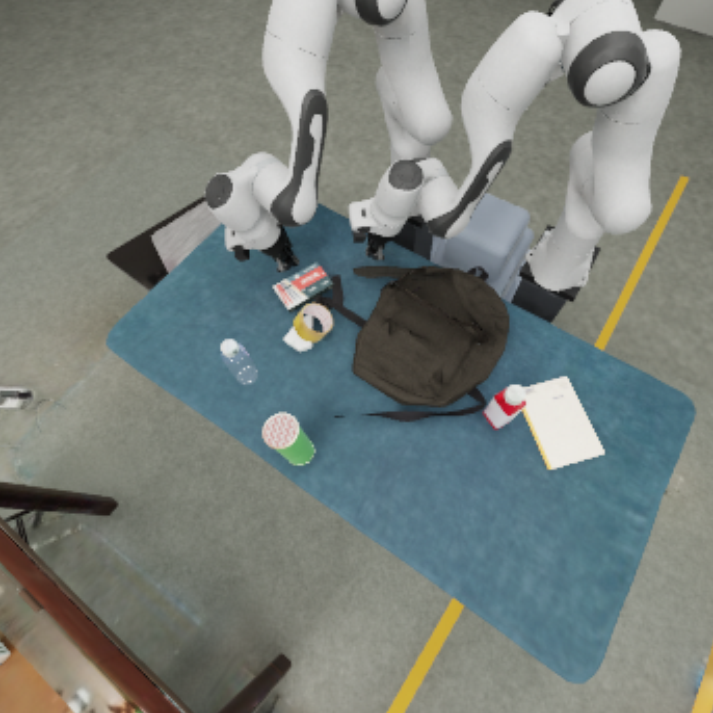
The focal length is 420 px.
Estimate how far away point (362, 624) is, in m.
1.51
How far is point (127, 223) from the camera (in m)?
2.31
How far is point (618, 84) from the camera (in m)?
0.60
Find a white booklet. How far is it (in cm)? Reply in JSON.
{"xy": [566, 412], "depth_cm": 104.8}
